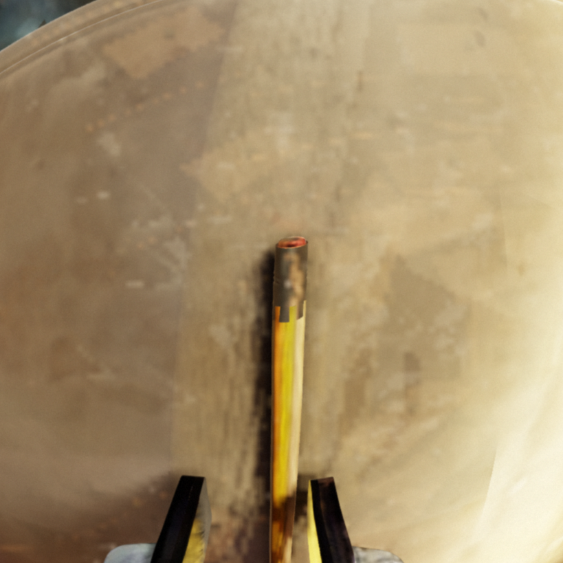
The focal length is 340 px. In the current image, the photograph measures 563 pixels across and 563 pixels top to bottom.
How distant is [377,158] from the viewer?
0.247 feet

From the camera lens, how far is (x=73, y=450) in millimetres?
89

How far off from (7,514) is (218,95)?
206mm

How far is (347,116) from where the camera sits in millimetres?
73

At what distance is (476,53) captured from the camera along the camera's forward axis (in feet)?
0.23

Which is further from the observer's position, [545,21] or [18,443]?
[18,443]

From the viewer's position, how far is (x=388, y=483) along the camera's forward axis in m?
0.09

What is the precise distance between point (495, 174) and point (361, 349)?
6.0 cm

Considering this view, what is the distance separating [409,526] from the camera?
9.6 centimetres

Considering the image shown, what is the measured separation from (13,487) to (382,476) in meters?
0.15

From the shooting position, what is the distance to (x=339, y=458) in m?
0.09

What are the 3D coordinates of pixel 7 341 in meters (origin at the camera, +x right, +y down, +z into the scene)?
(-0.088, 0.021, 0.082)

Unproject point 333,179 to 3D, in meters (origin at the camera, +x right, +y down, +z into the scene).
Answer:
(0.012, -0.024, 0.076)

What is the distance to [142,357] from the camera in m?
0.08

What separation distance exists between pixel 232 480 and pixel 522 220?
11.6cm

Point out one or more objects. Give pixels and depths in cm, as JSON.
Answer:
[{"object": "yellow pencil", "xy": [283, 299], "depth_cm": 7.3}]
